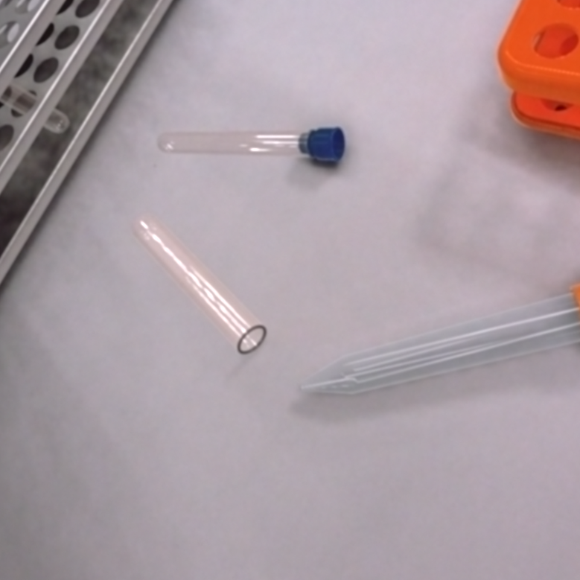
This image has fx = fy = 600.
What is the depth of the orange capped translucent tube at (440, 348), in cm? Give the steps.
True span ≈ 1.5 cm
Opposite edges: (436, 330), (446, 372)
Apparent span = sqrt((446 - 436)^2 + (372 - 330)^2) = 43 px
Distance = focal length * true span / apparent span = 600 * 1.5 / 43 = 20.9 cm
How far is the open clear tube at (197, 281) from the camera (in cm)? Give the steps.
True span ≈ 1.5 cm
Opposite edges: (186, 293), (209, 270)
Apparent span = sqrt((209 - 186)^2 + (293 - 270)^2) = 33 px
Distance = focal length * true span / apparent span = 600 * 1.5 / 33 = 27.3 cm
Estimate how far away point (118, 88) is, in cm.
36.8
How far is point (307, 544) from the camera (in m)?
0.221
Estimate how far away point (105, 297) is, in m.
0.310
